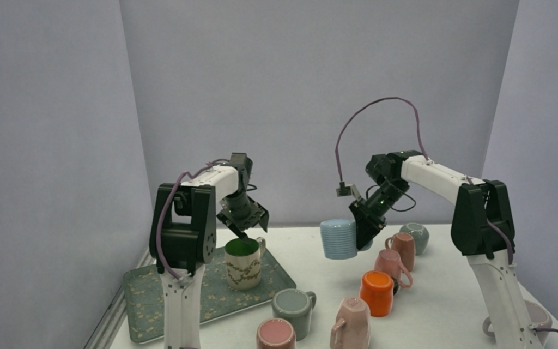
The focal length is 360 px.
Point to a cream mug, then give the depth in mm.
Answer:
[249,270], 1001 mm

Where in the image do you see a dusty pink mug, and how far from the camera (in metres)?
[355,330], 0.791 metres

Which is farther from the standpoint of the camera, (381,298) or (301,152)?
(301,152)

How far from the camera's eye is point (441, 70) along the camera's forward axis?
1187 millimetres

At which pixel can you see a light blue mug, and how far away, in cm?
(334, 234), 92.2 cm

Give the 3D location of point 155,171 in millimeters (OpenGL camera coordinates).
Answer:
(-451, 11, -1304)

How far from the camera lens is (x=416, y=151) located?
0.864 m

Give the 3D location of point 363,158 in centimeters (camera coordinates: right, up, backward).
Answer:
(30.5, 5.8, -129.7)

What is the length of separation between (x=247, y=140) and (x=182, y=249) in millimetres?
747

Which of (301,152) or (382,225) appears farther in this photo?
(301,152)

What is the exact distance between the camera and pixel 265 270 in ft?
3.654

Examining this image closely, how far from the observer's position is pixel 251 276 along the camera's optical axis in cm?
101.2

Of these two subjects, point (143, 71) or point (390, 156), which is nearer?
point (390, 156)

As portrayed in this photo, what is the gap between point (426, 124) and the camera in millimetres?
1254

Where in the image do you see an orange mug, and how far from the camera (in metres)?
(375, 297), 0.910 metres

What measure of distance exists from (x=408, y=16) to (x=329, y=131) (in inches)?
17.07

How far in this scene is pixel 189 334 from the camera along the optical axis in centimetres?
58.1

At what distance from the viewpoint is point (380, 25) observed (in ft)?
3.715

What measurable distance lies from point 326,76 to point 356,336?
790mm

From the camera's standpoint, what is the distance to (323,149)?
4.205ft

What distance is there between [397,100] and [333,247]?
0.591 metres
